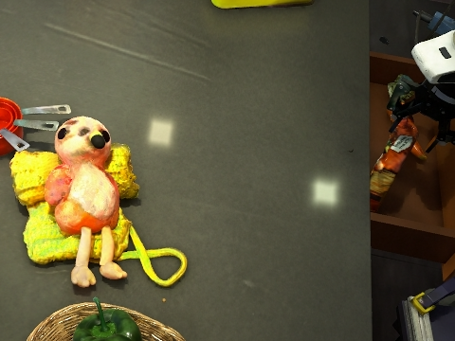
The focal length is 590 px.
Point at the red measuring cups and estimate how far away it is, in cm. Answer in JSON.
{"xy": [2, 145], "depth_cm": 91.4}
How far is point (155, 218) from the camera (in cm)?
88.2
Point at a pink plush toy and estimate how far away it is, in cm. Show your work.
Location: (68, 190)
Edges: (70, 119), (95, 283)
Size in pixels = √((95 - 70)² + (283 - 119)²) = 166 px
True size ≈ 22.9 cm
Distance = focal length × true size / size in pixels = 590 × 22.9 / 166 = 81.4 cm
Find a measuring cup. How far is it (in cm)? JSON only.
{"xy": [1, 124], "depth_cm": 96.1}
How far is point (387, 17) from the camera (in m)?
2.754
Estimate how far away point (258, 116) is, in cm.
102.7
